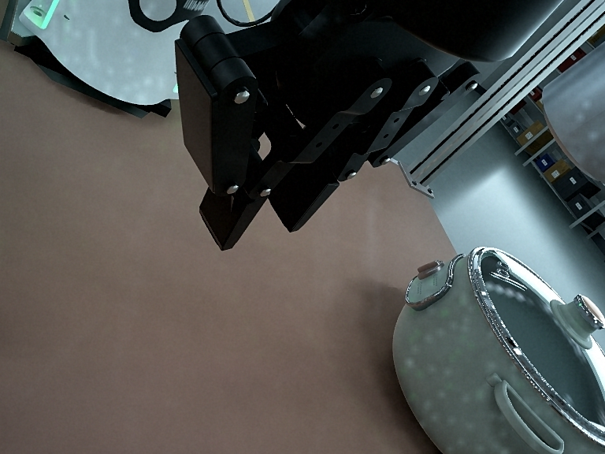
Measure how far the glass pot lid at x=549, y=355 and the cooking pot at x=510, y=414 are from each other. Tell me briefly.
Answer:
About 7.8 cm.
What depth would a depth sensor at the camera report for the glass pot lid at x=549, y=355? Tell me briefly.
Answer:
Around 51.6 cm.
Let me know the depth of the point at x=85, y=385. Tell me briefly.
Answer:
About 37.5 cm from the camera.
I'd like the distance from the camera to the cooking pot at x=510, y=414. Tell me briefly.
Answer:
Around 47.5 cm.
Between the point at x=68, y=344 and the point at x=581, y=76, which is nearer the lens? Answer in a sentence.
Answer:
Pretty sure it's the point at x=581, y=76.
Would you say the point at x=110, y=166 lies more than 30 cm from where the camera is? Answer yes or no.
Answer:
yes
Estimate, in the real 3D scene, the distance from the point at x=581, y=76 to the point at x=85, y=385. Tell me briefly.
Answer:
Approximately 36.6 cm.
